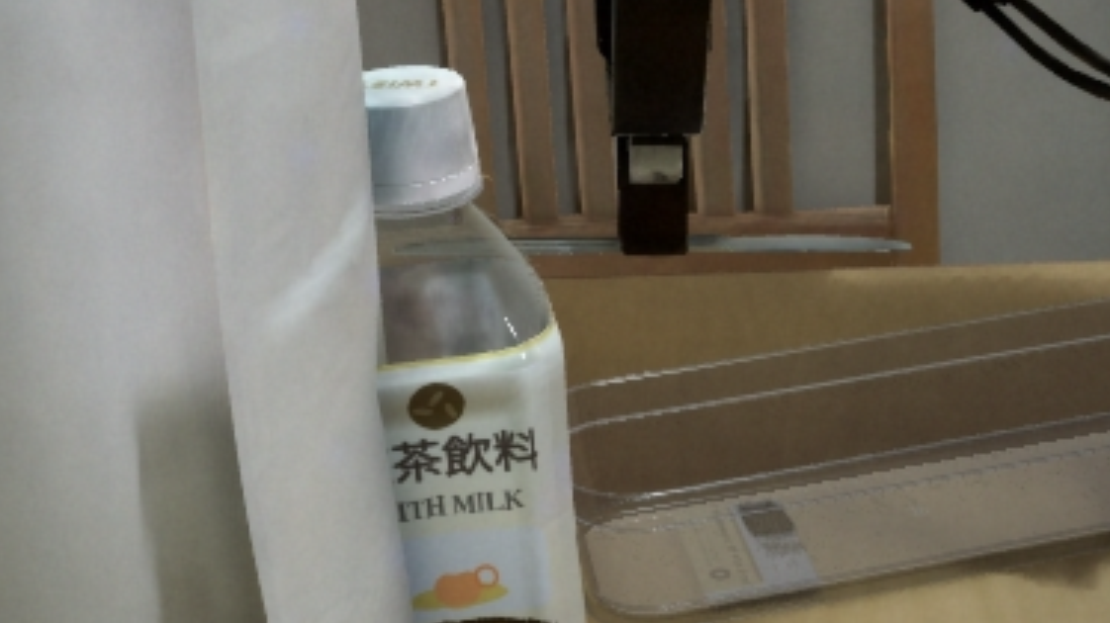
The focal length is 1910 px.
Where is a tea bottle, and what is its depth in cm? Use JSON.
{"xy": [503, 490], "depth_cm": 41.8}
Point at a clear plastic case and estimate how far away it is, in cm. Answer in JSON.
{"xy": [1063, 467], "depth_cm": 60.2}
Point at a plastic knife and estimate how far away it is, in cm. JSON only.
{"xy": [877, 244], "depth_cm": 60.7}
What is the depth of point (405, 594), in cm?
41.7
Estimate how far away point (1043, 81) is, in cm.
148.4
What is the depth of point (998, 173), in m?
1.513
